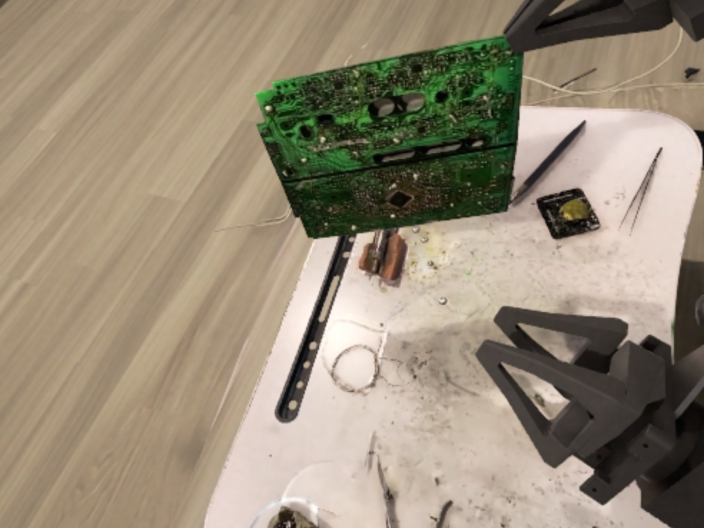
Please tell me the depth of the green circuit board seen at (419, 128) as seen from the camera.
35 cm
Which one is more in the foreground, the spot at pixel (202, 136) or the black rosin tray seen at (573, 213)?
The black rosin tray seen at (573, 213)
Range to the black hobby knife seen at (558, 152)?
58 cm
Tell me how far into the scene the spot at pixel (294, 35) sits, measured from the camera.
128 cm
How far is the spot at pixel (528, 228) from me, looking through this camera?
54 cm
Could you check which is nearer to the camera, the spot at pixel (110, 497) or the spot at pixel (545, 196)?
The spot at pixel (545, 196)
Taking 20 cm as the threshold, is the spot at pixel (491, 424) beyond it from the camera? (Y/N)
Y
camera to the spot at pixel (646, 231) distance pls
51 cm
